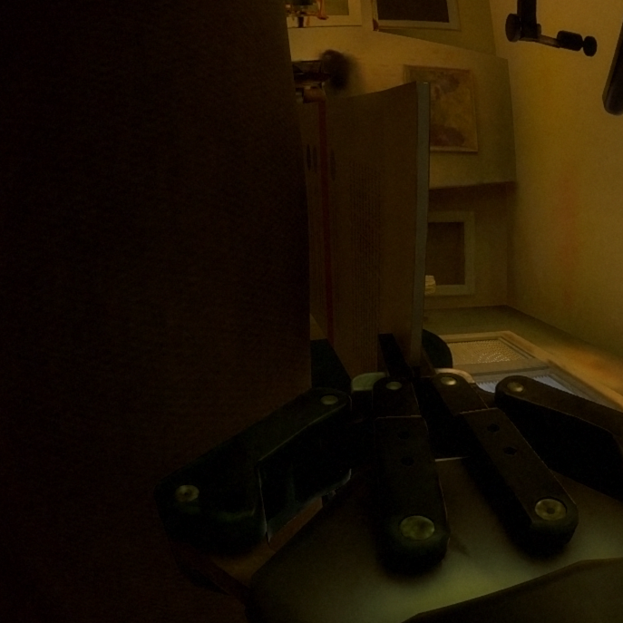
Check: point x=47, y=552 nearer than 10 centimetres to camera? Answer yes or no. no
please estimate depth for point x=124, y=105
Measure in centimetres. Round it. 13 centimetres
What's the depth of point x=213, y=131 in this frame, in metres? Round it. 0.15 metres
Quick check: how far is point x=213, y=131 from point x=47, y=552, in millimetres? 181 millimetres
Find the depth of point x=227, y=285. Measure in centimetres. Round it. 16 centimetres
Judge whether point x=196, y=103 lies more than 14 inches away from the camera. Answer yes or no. no
